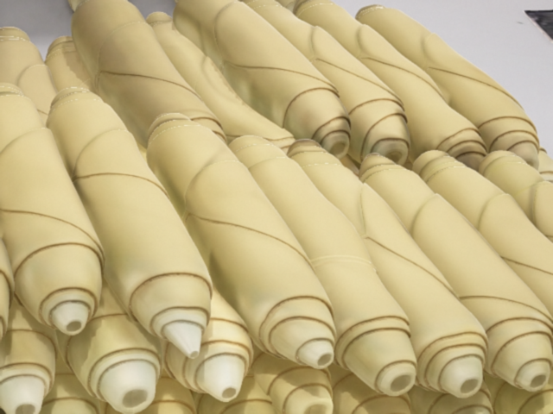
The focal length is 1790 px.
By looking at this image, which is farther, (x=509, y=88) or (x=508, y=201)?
(x=509, y=88)

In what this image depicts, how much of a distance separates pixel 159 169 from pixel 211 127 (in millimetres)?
77

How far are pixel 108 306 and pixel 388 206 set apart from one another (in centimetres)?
16.0

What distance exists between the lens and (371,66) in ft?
2.983

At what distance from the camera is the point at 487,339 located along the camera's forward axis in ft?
2.301

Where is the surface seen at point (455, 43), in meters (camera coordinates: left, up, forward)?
(-0.109, 0.100, 1.093)

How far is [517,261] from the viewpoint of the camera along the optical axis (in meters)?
0.754

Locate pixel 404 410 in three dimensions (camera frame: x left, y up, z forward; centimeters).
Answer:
(-5.0, -8.0, 69.8)

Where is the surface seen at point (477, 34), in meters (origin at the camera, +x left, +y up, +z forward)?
(-0.125, 0.108, 1.112)

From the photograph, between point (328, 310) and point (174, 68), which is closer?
point (328, 310)

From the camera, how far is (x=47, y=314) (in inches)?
25.29

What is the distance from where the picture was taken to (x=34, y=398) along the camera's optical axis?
2.098 feet

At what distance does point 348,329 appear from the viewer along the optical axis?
683 millimetres

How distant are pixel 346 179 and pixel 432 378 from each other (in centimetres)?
13.4

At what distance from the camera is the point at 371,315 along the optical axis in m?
0.684

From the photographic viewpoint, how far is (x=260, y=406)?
682 millimetres

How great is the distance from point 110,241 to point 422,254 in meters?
0.142

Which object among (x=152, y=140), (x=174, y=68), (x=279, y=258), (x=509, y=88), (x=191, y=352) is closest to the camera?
(x=191, y=352)

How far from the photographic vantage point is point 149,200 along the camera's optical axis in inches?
27.30

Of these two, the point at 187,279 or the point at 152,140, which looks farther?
the point at 152,140

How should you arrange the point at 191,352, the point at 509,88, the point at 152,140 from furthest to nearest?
the point at 509,88
the point at 152,140
the point at 191,352

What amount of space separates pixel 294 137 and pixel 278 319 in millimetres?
199

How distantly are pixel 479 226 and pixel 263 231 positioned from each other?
0.391ft
